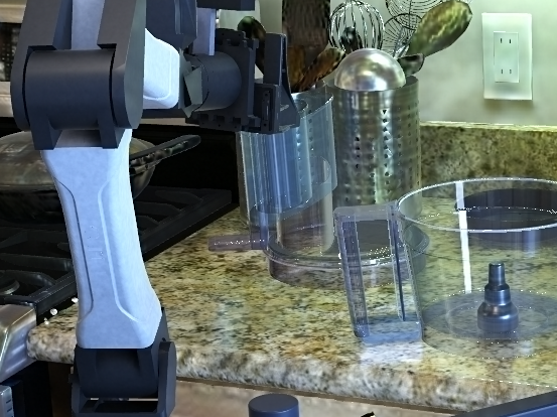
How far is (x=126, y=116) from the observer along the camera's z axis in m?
1.303

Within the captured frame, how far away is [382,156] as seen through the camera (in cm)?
218.4

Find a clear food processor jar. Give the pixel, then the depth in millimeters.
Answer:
(504,245), 1675 millimeters

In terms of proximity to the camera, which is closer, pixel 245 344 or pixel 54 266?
pixel 245 344

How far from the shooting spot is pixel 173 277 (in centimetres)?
205.2

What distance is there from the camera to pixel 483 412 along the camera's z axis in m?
1.008

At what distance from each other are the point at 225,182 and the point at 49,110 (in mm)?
1050

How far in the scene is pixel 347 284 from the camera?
1770 mm

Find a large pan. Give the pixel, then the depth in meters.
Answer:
(10,199), 2.130 meters

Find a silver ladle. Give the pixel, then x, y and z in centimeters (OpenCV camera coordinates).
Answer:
(356, 77), at (9.3, -15.8, 206.3)

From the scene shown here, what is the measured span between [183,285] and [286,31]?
1.351 feet

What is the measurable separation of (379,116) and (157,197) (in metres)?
0.374

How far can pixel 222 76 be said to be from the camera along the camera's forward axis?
167.6 centimetres

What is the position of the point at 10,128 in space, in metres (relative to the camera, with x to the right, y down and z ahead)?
(-0.385, -0.115, 2.464)

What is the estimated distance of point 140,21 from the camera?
4.415ft

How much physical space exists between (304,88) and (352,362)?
536 mm

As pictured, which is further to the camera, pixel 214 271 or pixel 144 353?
pixel 214 271

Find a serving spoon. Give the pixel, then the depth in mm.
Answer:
(449, 14), 2137 mm

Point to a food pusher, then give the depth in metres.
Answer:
[275, 190], 1.791 metres

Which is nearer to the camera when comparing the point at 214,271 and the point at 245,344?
the point at 245,344

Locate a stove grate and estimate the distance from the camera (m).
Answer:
(173, 224), 2.199 m

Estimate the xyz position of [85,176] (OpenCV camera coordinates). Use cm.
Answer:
(-15.1, -2.5, 133.9)

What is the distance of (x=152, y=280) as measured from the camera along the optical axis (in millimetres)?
2045
